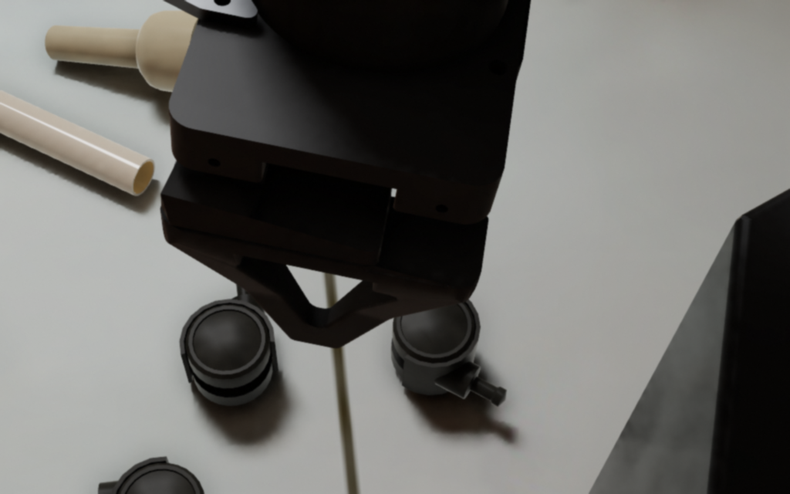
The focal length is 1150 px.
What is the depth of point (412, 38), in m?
0.222
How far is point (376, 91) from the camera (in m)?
0.226
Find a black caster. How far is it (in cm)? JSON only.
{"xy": [433, 357], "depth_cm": 46.9}
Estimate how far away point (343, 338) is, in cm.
29.9
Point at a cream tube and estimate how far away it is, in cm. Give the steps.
Pixel: (78, 150)
Edges: (63, 162), (79, 126)
Size in pixels = √((79 - 63)² + (162 - 126)²) = 39 px
Actual size ≈ 1.9 cm
Distance = focal length × actual size / size in pixels = 1150 × 1.9 / 39 = 56.0 cm
